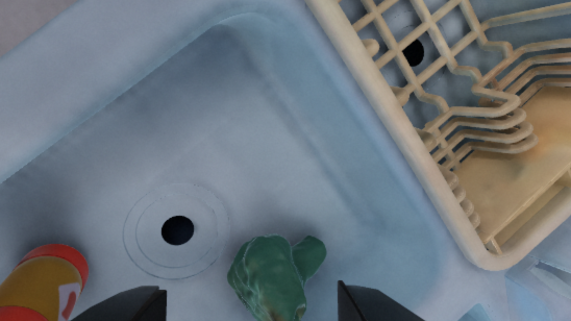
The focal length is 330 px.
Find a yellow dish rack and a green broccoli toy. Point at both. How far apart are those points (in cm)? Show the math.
Yellow dish rack: at (514, 181), depth: about 17.0 cm
Green broccoli toy: at (270, 295), depth: about 15.2 cm
Gap in the image plane: about 13.7 cm
Depth gap = 17.0 - 15.2 = 1.8 cm
Total distance = sqrt(gap in the image plane^2 + depth gap^2) = sqrt(13.7^2 + 1.8^2) = 13.8 cm
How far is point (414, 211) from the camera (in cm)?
15.9
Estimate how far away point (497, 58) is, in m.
0.216
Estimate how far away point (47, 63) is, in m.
0.108
